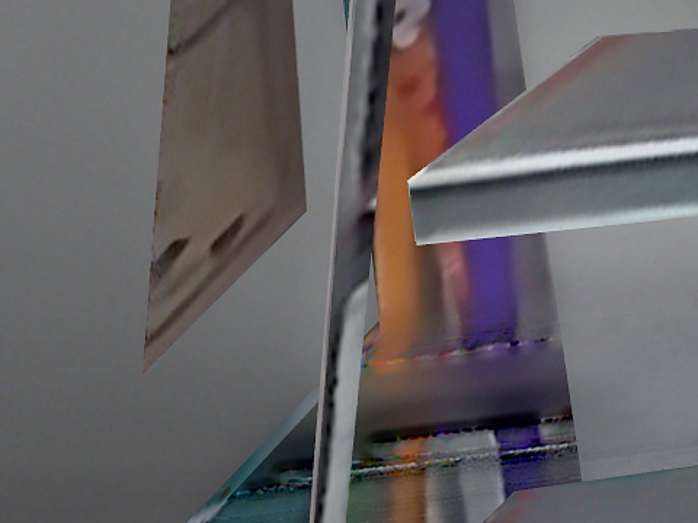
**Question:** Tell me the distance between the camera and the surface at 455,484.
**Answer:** Estimated at 648 mm.

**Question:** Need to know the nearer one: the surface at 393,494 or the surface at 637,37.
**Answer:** The surface at 637,37 is in front.

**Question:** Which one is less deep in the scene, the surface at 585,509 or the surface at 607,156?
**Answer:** The surface at 607,156 is the nearer one.

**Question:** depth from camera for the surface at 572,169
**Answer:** Depth: 355 mm.

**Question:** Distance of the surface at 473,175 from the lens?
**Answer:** It's roughly 353 mm from the lens.

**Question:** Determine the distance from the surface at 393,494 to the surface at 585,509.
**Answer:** Straight line: 254 mm.

